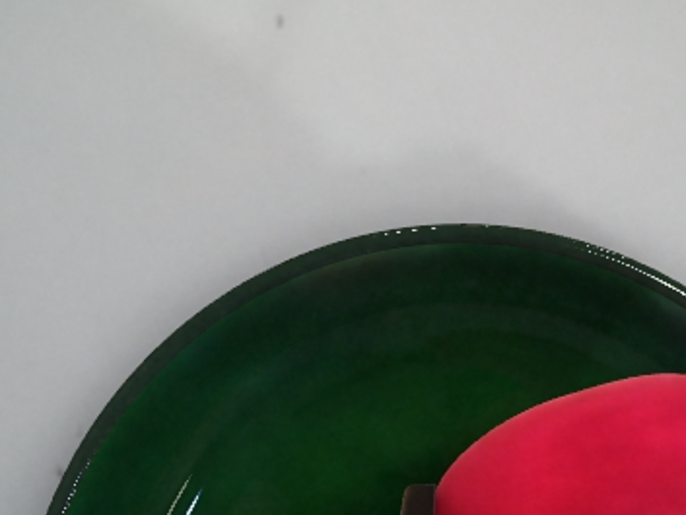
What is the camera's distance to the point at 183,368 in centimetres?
25.3

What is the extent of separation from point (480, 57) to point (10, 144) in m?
0.143

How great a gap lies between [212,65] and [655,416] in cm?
18.5

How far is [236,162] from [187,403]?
74 millimetres

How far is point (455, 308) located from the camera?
26.3 centimetres

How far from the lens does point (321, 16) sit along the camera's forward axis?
0.949 feet

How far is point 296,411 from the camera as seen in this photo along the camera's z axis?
0.893 feet

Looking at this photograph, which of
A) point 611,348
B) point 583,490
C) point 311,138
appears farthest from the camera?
point 311,138

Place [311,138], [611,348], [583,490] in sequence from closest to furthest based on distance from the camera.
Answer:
1. [583,490]
2. [611,348]
3. [311,138]

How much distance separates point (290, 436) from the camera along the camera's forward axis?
0.272 meters

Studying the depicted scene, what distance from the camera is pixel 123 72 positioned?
29.4 centimetres

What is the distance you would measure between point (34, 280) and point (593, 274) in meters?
0.163

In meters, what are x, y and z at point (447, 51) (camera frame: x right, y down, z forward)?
(0.032, -0.062, 0.283)

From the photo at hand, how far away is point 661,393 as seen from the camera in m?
0.162

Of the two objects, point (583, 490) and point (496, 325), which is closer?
point (583, 490)

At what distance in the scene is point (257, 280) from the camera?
247 millimetres

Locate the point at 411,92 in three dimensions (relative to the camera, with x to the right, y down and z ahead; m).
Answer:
(0.021, -0.049, 0.283)

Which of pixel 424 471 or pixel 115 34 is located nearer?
pixel 424 471

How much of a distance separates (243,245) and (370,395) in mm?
58

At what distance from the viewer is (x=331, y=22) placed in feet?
0.947

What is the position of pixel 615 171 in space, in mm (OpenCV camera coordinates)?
(80, -25, 272)

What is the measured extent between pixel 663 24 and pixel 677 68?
0.014 meters
